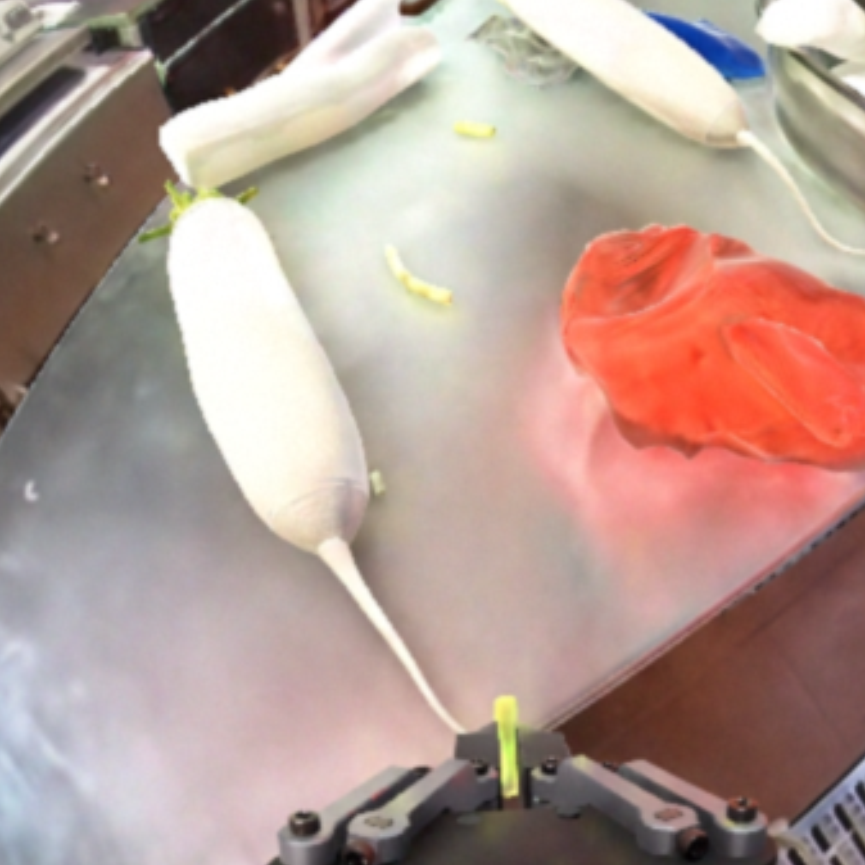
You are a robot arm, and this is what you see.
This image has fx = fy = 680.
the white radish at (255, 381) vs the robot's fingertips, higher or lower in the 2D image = higher
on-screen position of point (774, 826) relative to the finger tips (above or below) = below
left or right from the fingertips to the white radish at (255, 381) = left
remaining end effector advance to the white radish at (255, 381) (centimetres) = 4.9
